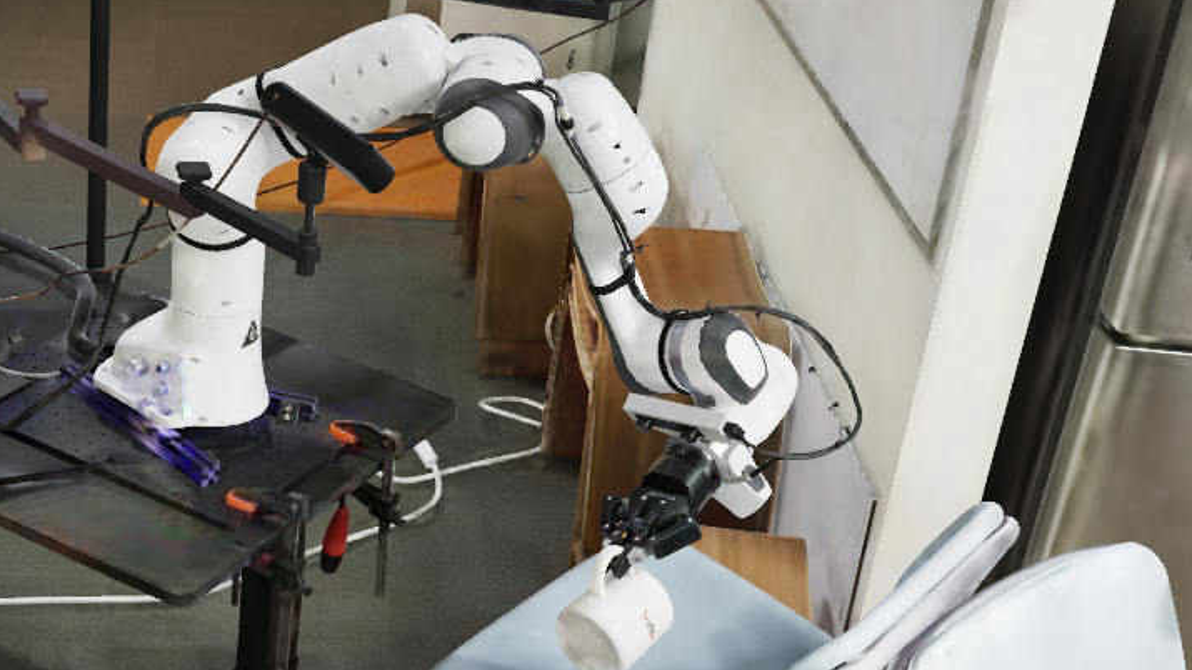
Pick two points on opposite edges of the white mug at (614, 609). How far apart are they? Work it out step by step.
Physical size: about 13.2 cm
Opposite edges: (570, 658), (649, 573)
Size in the image = sqrt((649 - 570)^2 + (658 - 573)^2) = 116 px
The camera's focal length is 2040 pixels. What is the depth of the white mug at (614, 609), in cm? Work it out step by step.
Depth = focal length * physical size / size in the image = 2040 * 13.2 / 116 = 232.1 cm
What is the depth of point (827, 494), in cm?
325.2
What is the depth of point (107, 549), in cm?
233.1
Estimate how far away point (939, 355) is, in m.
2.83
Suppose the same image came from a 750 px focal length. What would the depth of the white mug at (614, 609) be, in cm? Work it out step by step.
Depth = focal length * physical size / size in the image = 750 * 13.2 / 116 = 85.3 cm
